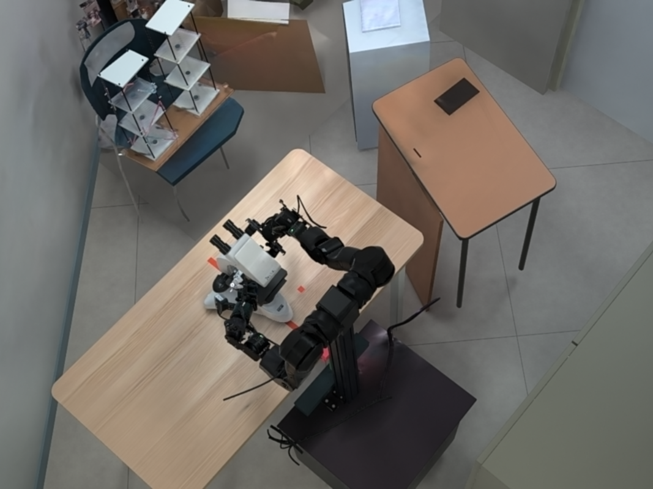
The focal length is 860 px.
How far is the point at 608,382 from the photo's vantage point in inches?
92.82

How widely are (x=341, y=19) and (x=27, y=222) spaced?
1.97 meters

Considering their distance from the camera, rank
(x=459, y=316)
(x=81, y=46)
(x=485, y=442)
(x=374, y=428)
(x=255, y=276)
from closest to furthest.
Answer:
1. (x=255, y=276)
2. (x=374, y=428)
3. (x=485, y=442)
4. (x=459, y=316)
5. (x=81, y=46)

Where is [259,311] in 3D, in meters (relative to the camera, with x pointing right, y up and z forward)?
(-0.218, -0.219, 2.812)

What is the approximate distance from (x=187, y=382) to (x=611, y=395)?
129.2 cm

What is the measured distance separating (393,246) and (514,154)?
561 millimetres

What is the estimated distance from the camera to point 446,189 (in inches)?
118.33

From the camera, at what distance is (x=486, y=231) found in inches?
148.90

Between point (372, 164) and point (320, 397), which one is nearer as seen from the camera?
point (320, 397)

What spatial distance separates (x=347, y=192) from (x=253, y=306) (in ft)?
2.13

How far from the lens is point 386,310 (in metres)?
3.63

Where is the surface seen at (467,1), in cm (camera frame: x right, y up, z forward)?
(66.1, 114.3, 401.4)

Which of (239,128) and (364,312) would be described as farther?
(239,128)

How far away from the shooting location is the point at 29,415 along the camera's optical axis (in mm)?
3268

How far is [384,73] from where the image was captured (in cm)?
355.7

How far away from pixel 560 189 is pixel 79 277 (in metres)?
2.18

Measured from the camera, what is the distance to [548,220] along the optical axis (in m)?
3.79

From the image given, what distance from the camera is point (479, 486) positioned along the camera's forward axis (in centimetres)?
244.5

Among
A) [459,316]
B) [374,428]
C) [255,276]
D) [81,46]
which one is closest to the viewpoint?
[255,276]

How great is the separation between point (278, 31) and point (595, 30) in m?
1.44

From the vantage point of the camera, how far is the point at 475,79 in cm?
322.4

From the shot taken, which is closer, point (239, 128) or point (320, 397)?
point (320, 397)

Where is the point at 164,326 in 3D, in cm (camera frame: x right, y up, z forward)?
(-53.3, -27.1, 284.0)
